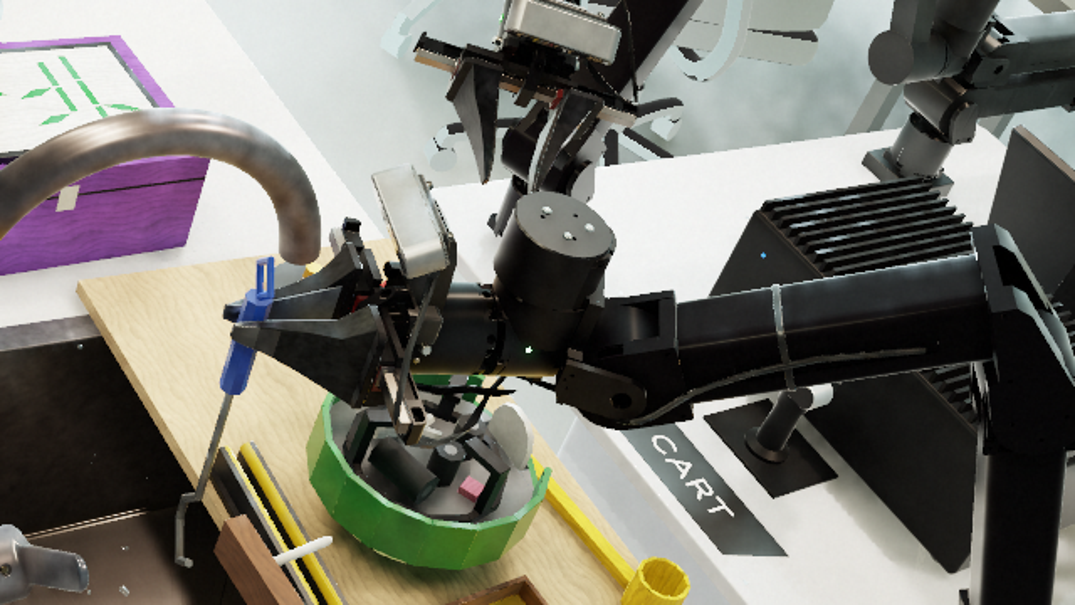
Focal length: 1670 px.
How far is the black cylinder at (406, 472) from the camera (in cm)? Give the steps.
True size ≈ 4.8 cm
Edges: (375, 445), (430, 493)
Apparent size = sqrt((430 - 375)^2 + (493 - 445)^2) = 73 px
Depth = focal length * true size / apparent size = 1670 * 4.8 / 73 = 109.8 cm
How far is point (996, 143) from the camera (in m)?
2.12
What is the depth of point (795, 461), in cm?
146.9
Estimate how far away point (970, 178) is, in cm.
201.6
